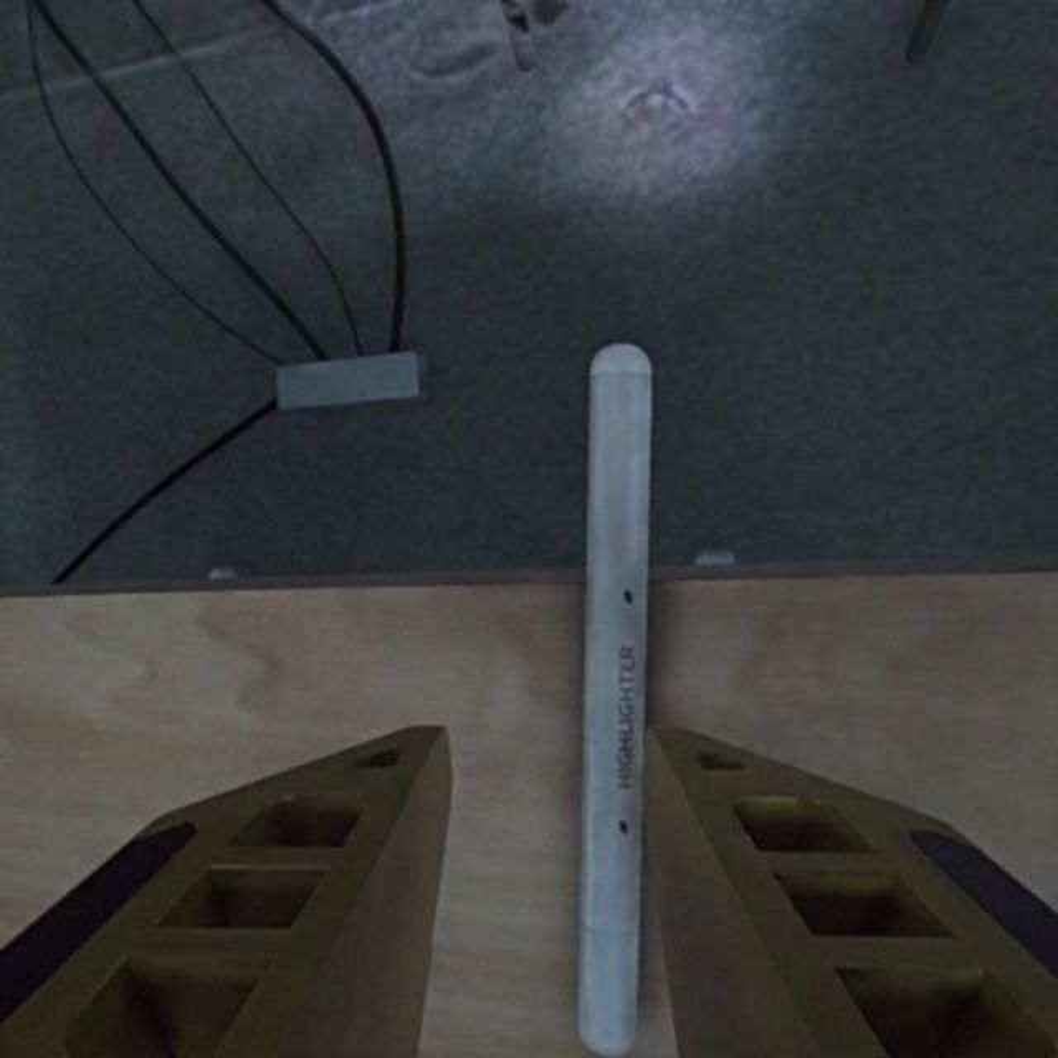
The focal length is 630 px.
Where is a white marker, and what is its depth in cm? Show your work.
Position in the image: (607, 412)
Opposite edges: (610, 933), (621, 343)
Apparent span = sqrt((621 - 610)^2 + (933 - 343)^2) = 590 px
Actual span: about 11.9 cm
Distance from the camera = focal length * actual span / apparent span = 630 * 11.9 / 590 = 12.7 cm
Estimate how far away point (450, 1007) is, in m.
0.153
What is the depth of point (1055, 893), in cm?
12.2
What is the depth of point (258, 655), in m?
0.158
